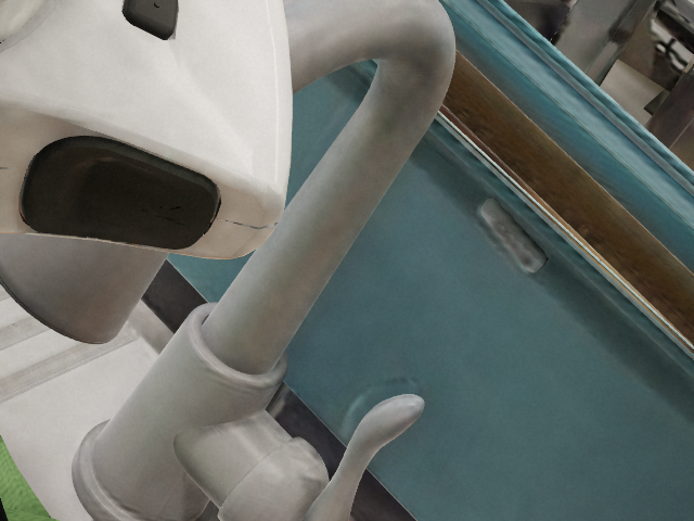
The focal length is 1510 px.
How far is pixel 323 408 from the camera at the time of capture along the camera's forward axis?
50.2cm

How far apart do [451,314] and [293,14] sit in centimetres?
14.4

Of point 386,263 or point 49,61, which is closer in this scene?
point 49,61

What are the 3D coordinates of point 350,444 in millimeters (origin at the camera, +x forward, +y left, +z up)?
(447, -1, -54)

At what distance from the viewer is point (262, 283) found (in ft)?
1.453

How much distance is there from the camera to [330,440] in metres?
0.549

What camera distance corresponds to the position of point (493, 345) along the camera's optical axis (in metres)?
0.455

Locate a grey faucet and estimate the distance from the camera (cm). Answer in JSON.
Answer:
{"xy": [419, 96], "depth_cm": 39.6}

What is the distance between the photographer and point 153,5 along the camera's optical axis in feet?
0.796

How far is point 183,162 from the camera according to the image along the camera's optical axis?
0.235 metres

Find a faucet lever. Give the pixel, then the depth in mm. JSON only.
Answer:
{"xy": [341, 490], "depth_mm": 455}

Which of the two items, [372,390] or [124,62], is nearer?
[124,62]

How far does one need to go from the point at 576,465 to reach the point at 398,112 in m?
0.124

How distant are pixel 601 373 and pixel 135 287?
149 mm

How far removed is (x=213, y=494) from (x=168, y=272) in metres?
0.124

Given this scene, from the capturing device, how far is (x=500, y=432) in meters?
0.464

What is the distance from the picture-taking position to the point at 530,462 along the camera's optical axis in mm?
460

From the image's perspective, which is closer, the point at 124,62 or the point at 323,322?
the point at 124,62

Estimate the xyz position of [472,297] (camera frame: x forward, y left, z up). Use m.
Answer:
(0.454, -0.038, -0.011)
